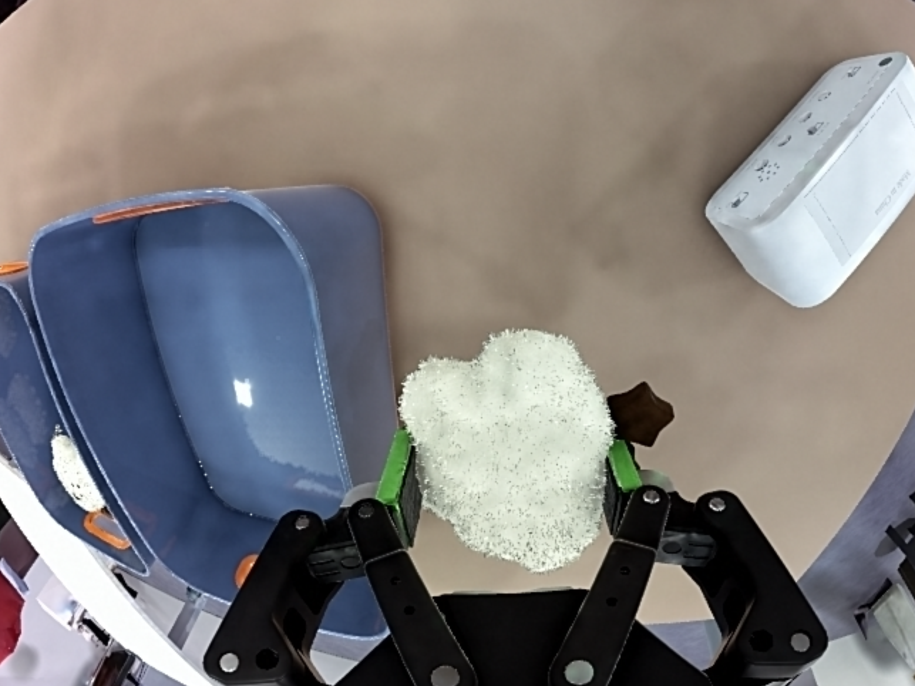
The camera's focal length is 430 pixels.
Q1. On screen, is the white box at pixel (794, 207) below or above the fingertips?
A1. Above.

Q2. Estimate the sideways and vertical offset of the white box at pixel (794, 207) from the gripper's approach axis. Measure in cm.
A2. Right by 10.8 cm; up by 9.4 cm.

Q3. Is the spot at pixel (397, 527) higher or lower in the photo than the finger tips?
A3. Lower.

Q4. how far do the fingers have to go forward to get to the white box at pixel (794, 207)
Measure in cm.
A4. 0.6 cm.

